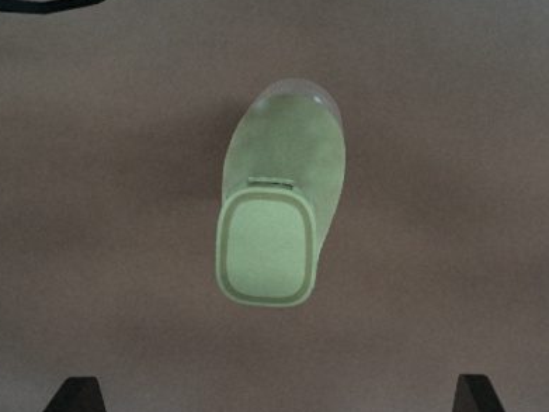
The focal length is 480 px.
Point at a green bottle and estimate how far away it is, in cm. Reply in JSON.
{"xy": [302, 196], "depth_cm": 17.8}
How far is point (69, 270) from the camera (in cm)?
45.2
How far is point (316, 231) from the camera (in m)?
0.18
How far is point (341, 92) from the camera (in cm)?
37.2
